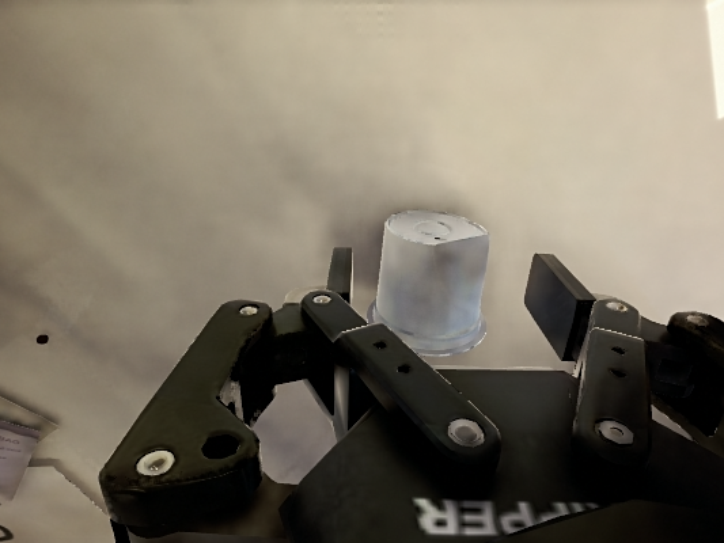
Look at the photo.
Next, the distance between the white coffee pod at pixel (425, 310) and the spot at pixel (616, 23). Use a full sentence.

The Euclidean distance from the white coffee pod at pixel (425, 310) to the spot at pixel (616, 23) measures 11.6 centimeters.

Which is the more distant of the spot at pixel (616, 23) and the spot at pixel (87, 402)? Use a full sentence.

As for the spot at pixel (616, 23) and the spot at pixel (87, 402), the farther away is the spot at pixel (87, 402).

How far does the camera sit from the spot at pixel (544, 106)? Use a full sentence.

From the look of it, the spot at pixel (544, 106) is 16.4 centimeters from the camera.

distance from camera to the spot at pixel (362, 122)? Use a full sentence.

Relative to the camera, the spot at pixel (362, 122) sits at a depth of 16.8 centimeters.

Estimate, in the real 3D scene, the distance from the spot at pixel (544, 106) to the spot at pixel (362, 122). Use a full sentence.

distance from the spot at pixel (544, 106) to the spot at pixel (362, 122) is roughly 6.7 centimeters

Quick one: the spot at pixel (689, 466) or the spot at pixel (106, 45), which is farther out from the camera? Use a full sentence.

Between the spot at pixel (106, 45) and the spot at pixel (689, 466), the more distant from the lens is the spot at pixel (106, 45).

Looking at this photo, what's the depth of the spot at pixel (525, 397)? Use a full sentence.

Along the camera's viewing axis, the spot at pixel (525, 397) is 9.2 centimeters out.

